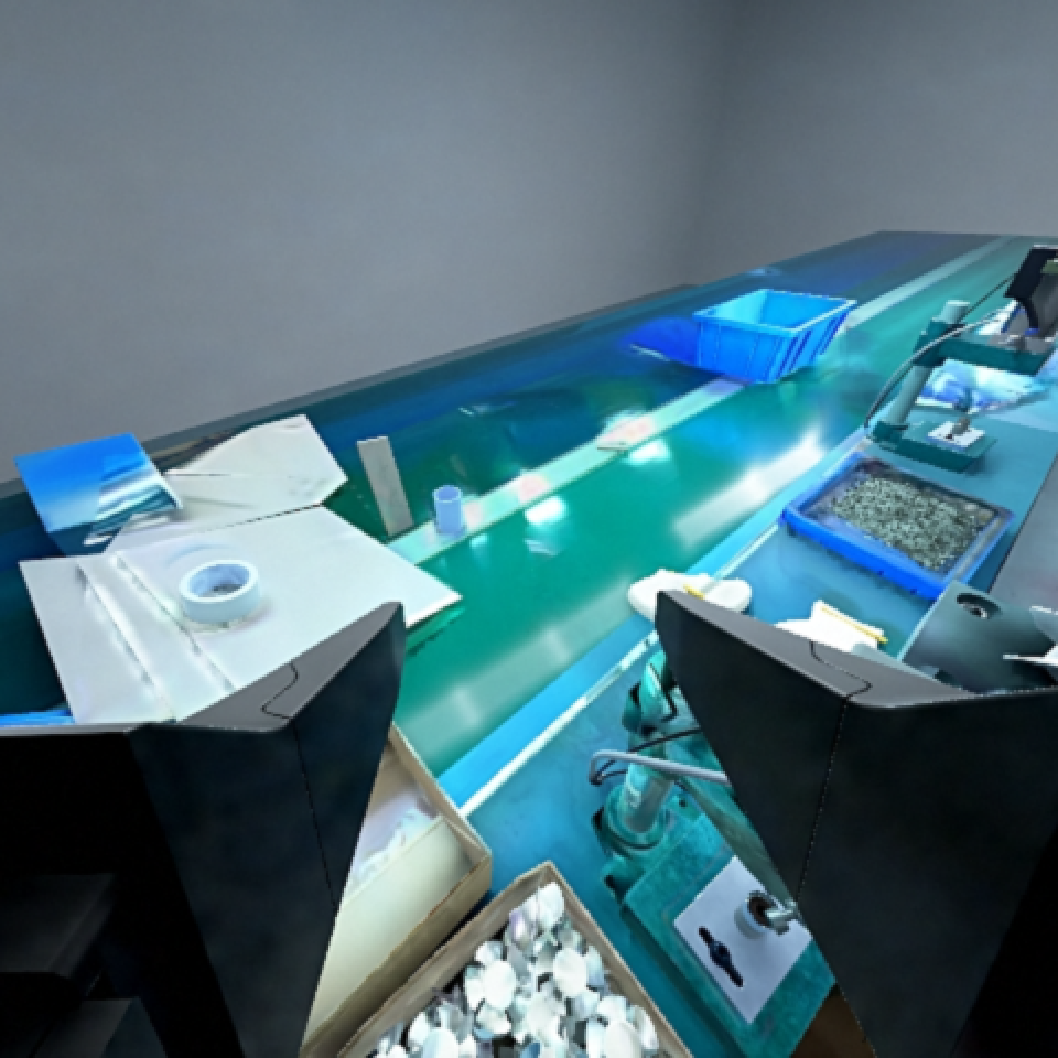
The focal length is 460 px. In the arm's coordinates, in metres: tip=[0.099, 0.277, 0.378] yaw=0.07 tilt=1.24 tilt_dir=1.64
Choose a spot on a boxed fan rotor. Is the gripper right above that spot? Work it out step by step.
Boxed fan rotor: pixel (514, 999)
Spot straight below the gripper: (518, 952)
Offset right in the picture ≈ -0.005 m
Offset up in the picture ≈ -0.024 m
Picture right, in the arm's axes = (cos(yaw), sin(yaw)) = (cos(0.07), sin(0.07)) = (0.998, 0.070)
Picture up, in the arm's axes = (-sin(yaw), cos(yaw)) = (-0.070, 0.998)
Move = offset right × picture right + offset up × picture up = -0.005 × (0.998, 0.070) + (-0.024) × (-0.070, 0.998) = (-0.003, -0.024) m
New position = tip + move = (0.099, 0.277) + (-0.003, -0.024) = (0.096, 0.253) m
Distance to move = √((-0.003)² + (-0.024)²) = 0.024 m
Lined up (within 0.02 m)? 0.024 ≥ 0.02, so no
